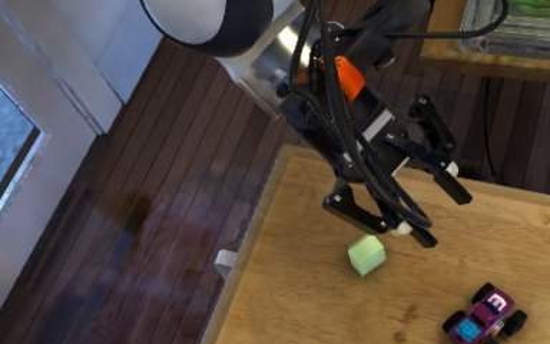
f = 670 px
<question>Can you tell how far point column 272, row 86 is from the camera? Give it in m.</question>
<answer>0.57</answer>
<question>Is the camera more than 2 m away from point column 489, row 58? Reply YES or NO.</question>
<answer>NO</answer>
<question>What's the depth of point column 37, row 79 in this frame? Give it in m.</question>
<answer>1.85</answer>
<question>depth of point column 165, row 209
Give it in m.</question>
<answer>1.93</answer>
<question>Checking: how far is point column 136, row 264 from my camera right now? Give it in m.</question>
<answer>1.85</answer>
<question>How far is it from point column 136, row 264 over to point column 489, row 58? Give it in m.</question>
<answer>1.24</answer>
